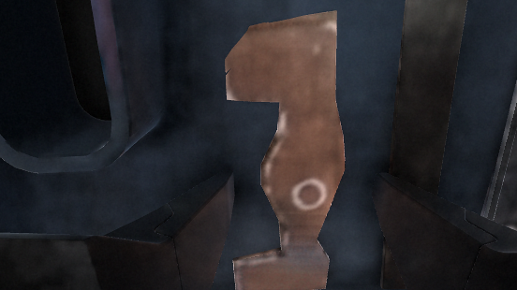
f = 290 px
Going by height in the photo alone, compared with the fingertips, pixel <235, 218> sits lower.
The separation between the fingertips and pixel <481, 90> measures 7.2 cm.
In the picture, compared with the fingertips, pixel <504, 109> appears higher.
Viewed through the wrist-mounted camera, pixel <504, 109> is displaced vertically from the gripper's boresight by 2.8 cm up.
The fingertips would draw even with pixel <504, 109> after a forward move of 0.8 cm.
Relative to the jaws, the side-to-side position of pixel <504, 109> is 7.2 cm to the right.
